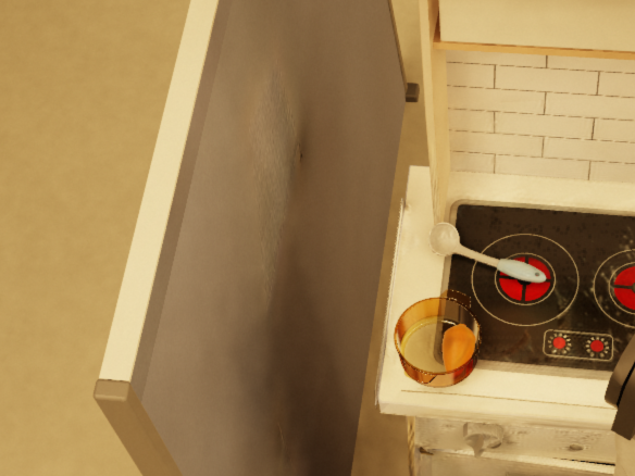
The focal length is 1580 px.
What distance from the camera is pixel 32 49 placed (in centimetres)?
271.3

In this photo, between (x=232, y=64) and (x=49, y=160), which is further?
(x=49, y=160)

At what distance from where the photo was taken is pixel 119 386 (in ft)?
4.199

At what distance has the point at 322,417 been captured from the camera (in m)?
2.027

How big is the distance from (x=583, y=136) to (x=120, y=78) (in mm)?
1238

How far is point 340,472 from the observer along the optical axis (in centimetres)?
215.9

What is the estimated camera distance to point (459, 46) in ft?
4.587

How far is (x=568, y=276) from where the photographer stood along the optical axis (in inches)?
62.61

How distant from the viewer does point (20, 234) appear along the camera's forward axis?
8.240ft

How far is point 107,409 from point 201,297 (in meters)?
0.213

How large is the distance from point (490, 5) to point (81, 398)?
3.933 ft

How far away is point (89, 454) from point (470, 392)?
91.2cm

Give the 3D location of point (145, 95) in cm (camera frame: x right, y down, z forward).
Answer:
(-28.8, -23.9, 263.7)

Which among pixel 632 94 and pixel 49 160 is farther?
pixel 49 160

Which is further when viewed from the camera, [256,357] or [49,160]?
[49,160]

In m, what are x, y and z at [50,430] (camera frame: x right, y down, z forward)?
(-0.392, 0.284, 2.321)

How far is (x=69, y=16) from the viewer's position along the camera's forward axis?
9.004ft

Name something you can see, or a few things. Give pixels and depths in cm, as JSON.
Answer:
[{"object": "amber clear pot", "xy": [424, 321], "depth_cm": 157.3}, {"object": "spoon", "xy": [438, 243], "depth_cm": 162.0}]
